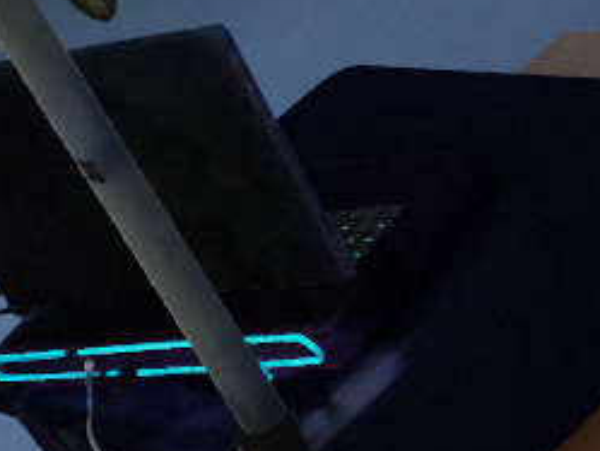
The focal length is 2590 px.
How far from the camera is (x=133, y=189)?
5.822ft

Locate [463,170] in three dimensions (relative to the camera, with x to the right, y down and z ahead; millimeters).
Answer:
(133, -45, 2113)

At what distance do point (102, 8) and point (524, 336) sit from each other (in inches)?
16.97

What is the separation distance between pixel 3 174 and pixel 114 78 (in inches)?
7.74

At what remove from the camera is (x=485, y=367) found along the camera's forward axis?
2.08m

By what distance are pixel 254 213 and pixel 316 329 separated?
102 millimetres

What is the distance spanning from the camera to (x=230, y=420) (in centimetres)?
202.5

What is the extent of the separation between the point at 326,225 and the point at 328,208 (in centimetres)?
21.6

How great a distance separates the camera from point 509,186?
2124mm

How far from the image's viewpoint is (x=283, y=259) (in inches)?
78.76

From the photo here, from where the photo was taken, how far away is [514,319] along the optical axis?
209.3cm

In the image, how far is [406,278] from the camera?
2.04 meters

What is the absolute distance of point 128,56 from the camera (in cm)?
194.8

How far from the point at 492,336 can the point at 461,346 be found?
0.03 metres

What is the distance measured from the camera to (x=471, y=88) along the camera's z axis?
2339 mm

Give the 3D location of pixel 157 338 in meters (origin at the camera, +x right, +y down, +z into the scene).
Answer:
(-0.116, 0.092, 2.107)

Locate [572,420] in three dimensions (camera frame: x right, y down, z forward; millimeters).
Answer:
(227, 163, 2156)

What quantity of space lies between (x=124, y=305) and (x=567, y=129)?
0.40 metres
